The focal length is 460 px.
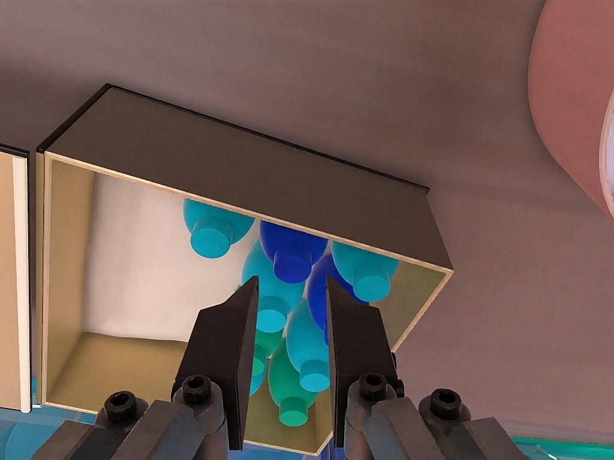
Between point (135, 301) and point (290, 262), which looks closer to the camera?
point (290, 262)

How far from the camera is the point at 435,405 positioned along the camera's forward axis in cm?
8.1

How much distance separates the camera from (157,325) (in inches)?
9.10

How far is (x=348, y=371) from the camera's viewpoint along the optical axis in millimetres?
94

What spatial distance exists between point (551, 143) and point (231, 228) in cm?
12.0

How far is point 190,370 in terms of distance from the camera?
94 mm

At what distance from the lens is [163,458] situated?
6.9 centimetres

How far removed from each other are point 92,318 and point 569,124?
8.47 inches

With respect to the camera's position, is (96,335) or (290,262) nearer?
(290,262)

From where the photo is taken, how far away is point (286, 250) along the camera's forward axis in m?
0.156

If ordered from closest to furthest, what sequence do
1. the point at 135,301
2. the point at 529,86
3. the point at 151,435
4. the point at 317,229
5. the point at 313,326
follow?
the point at 151,435 < the point at 317,229 < the point at 529,86 < the point at 313,326 < the point at 135,301

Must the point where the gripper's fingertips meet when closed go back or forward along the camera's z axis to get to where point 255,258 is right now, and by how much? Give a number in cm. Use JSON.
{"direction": "forward", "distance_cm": 3.0}

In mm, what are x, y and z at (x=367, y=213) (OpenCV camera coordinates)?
(21, -6, 160)

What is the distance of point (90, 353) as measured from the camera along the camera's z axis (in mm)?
220

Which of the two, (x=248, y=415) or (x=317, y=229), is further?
(x=248, y=415)

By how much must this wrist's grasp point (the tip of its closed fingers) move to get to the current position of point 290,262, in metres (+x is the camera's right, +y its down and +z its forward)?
(-0.001, -0.006, 0.001)

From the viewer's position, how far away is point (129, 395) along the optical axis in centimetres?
8.2

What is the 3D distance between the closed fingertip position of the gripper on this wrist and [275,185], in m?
0.033

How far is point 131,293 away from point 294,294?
90mm

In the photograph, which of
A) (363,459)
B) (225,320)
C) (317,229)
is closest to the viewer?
(363,459)

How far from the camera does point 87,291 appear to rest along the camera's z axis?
0.677ft

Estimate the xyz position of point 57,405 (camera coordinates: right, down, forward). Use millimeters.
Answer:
(-108, 76, 197)

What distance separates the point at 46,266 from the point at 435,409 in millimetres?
130

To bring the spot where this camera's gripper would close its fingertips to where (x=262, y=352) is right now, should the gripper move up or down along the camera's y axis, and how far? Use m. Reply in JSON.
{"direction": "down", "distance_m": 0.034}

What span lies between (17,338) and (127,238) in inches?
2.18

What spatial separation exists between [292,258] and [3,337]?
109 millimetres

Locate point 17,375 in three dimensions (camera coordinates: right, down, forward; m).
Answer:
(-0.113, 0.057, 0.178)
